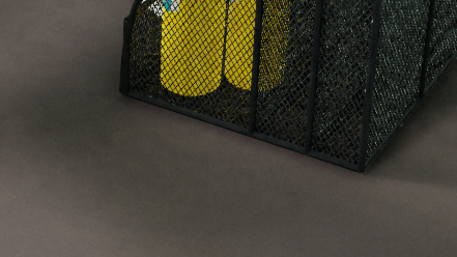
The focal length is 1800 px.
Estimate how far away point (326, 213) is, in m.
0.824
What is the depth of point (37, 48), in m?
0.928
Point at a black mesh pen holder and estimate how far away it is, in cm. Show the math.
Location: (319, 52)
Opposite edges: (119, 86), (432, 86)
Apparent span = 432 - 119 = 313 px
Actual span ≈ 15.6 cm
Depth = focal length * actual span / apparent span = 1800 * 15.6 / 313 = 89.7 cm
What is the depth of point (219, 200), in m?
0.828
